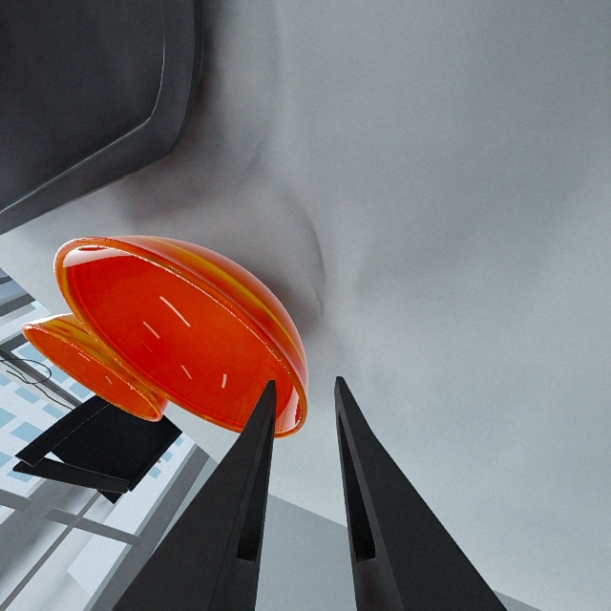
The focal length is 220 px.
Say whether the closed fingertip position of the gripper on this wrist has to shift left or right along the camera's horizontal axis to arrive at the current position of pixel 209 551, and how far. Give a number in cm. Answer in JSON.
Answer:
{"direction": "left", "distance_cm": 2.2}

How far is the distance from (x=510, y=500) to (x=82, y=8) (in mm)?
424

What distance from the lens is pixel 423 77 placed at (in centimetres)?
6.8

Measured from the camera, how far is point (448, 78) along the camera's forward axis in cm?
6.6

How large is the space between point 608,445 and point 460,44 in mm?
217

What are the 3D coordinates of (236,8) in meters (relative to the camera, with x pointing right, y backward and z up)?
(-0.023, -0.072, 0.099)

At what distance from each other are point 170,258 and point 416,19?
4.10 inches

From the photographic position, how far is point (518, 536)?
0.796 feet

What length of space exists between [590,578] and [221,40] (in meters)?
0.562

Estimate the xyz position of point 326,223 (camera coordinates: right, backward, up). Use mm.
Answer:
(10, -105, 40)

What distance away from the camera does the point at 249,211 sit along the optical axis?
115mm

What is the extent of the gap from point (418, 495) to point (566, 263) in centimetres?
10.1

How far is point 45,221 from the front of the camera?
185mm

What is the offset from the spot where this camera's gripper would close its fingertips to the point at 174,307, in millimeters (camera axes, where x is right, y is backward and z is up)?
(-102, -56, 39)

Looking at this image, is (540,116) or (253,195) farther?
(253,195)

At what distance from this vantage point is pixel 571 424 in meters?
0.128

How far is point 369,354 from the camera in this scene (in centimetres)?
15.0

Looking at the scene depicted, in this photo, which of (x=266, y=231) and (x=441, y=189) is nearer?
(x=441, y=189)

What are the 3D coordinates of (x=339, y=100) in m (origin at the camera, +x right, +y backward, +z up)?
(0.012, -0.078, 0.073)

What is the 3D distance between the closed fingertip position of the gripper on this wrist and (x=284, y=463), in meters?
0.370

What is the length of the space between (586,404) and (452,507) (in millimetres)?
233

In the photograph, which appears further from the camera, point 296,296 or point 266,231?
point 296,296

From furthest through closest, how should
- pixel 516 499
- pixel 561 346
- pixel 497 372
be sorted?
pixel 516 499 → pixel 497 372 → pixel 561 346

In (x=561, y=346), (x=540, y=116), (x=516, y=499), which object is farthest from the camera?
(x=516, y=499)

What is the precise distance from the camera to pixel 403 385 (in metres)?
0.157

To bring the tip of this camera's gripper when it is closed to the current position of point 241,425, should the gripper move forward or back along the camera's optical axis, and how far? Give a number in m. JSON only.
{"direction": "forward", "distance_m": 0.054}

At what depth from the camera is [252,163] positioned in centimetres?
10.0
